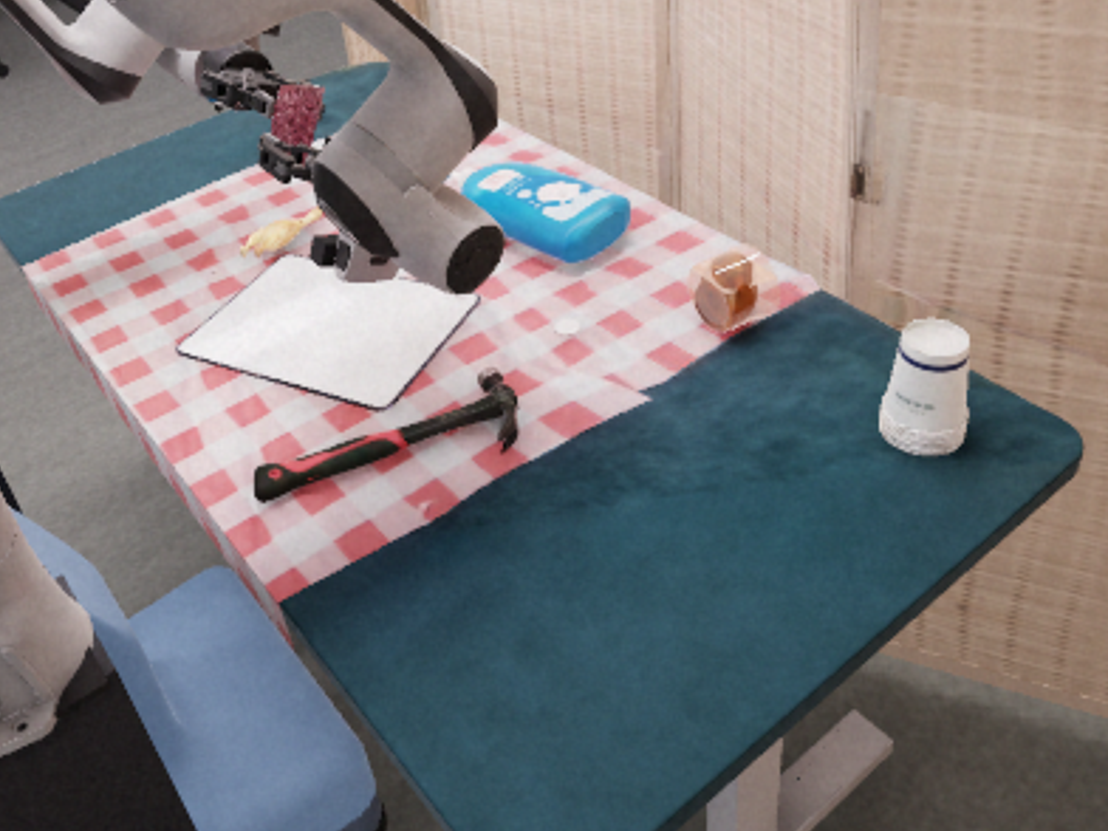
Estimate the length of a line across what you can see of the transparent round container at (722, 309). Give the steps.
Real size ≈ 9.5 cm
Edge pixels: (689, 298), (776, 307)
Size in the image = √((776 − 689)² + (307 − 298)²) = 87 px
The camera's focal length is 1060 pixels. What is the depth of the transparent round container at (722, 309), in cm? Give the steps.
Distance = focal length × real size / size in the image = 1060 × 9.5 / 87 = 115.7 cm
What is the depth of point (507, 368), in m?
1.171
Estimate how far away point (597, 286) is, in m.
1.279
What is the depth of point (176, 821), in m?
1.027
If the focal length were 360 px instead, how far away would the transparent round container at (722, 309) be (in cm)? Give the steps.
Distance = focal length × real size / size in the image = 360 × 9.5 / 87 = 39.3 cm
